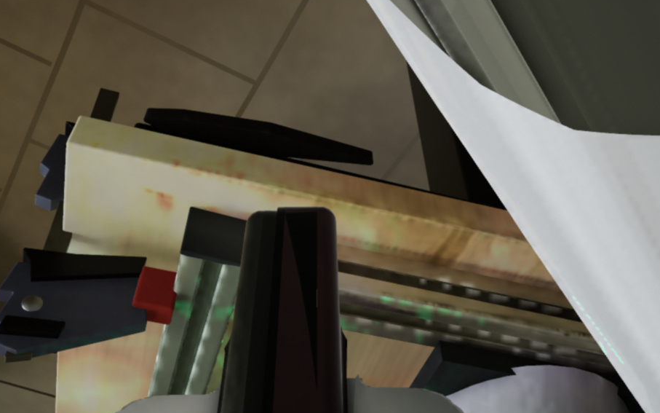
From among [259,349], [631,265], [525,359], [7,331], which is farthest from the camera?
[525,359]

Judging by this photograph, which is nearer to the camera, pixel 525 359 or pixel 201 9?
pixel 525 359

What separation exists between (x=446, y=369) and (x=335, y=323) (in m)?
0.380

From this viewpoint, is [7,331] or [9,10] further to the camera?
[9,10]

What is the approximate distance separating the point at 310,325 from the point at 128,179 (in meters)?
0.356

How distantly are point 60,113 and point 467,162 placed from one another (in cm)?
95.7

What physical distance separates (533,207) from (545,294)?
0.467m

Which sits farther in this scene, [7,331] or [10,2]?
[10,2]

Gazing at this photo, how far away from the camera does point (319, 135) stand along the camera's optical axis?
1297 millimetres

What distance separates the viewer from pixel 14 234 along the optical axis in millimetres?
1459

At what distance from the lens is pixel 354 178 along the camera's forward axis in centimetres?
44.0

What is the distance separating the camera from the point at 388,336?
1.453 ft

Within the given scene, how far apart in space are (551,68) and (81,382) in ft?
1.755

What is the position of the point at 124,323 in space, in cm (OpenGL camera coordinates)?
(-11.6, -6.6, -39.3)

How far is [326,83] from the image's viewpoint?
122.6cm

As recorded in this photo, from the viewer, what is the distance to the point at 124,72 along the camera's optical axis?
1.210 m

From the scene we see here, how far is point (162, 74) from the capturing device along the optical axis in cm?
121.3

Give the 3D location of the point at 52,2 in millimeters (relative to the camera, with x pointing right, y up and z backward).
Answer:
(-450, 331, -1126)

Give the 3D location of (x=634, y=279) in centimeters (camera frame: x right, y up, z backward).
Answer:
(0.9, -0.2, -2.1)

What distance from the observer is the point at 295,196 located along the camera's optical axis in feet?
1.365

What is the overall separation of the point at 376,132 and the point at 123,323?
946 millimetres

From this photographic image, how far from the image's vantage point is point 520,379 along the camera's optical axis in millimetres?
436

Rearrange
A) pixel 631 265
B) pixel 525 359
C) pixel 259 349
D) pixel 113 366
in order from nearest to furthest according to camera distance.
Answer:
pixel 631 265, pixel 259 349, pixel 525 359, pixel 113 366
